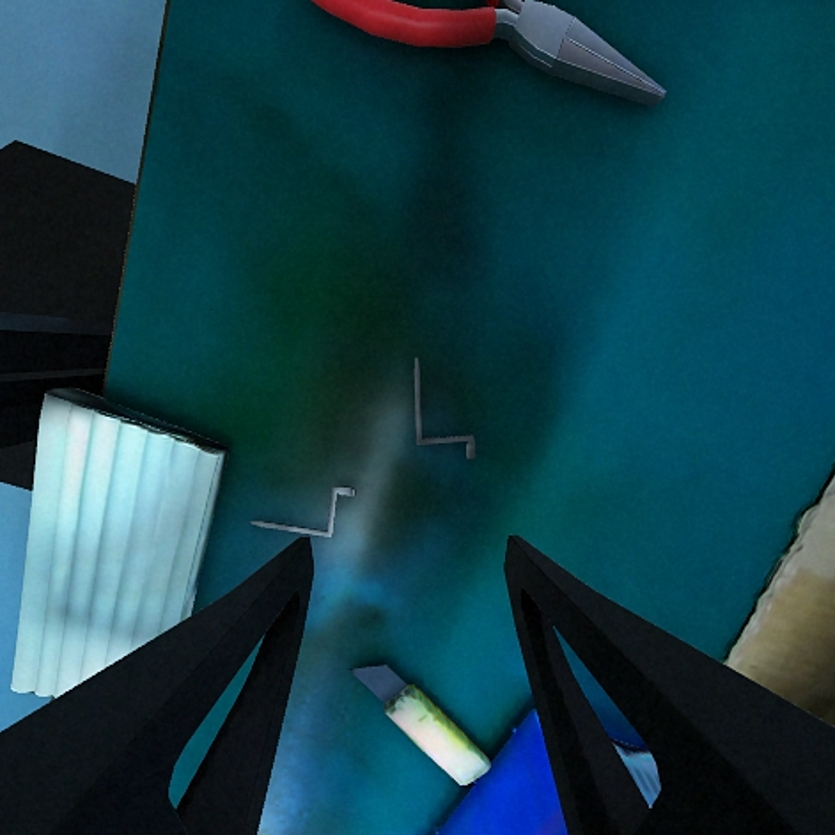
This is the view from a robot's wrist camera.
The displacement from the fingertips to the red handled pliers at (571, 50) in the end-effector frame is 64 mm to the right, 156 mm up and 98 mm forward.
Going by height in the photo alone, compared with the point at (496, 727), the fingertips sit higher.
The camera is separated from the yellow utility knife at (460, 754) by 208 mm.
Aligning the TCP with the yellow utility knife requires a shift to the right.
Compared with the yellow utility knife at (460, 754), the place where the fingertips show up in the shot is higher.
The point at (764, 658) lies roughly 248 mm from the fingertips.
